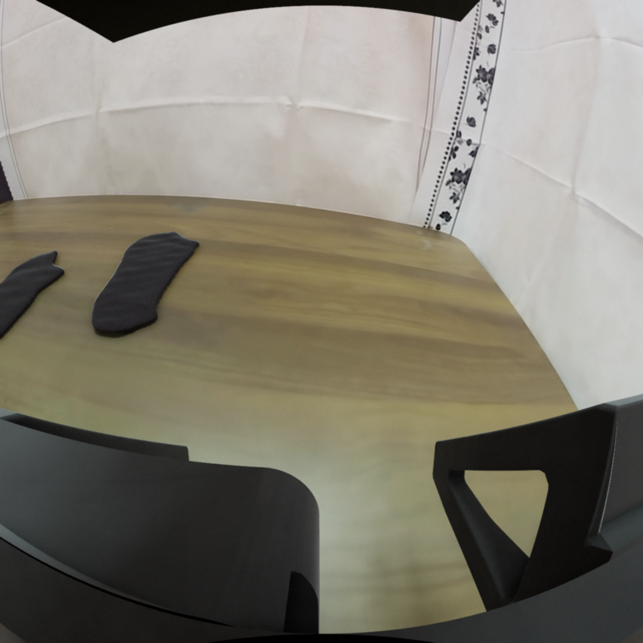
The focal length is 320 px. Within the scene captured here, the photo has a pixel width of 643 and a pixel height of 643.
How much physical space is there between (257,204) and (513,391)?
0.457 m

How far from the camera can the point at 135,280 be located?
28.2 cm

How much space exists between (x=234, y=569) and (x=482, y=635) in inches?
0.57

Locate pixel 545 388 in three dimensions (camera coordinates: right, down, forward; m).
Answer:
(0.214, 0.064, 0.254)

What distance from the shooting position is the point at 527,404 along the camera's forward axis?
0.236 meters

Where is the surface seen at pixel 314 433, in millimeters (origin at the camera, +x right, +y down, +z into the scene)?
(-4, 69, 193)

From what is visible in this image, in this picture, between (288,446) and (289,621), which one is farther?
(288,446)

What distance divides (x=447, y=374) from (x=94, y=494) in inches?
10.38

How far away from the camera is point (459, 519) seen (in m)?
0.077

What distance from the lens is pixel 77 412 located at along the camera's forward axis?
16.6 cm

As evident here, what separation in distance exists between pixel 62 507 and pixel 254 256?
35.6 cm

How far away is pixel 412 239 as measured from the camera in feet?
1.593

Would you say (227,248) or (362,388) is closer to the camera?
(362,388)

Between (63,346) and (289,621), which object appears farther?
(63,346)

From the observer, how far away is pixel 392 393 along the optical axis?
0.752 feet

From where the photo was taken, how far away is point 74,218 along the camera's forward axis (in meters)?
0.400

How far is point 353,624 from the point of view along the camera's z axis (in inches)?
4.11
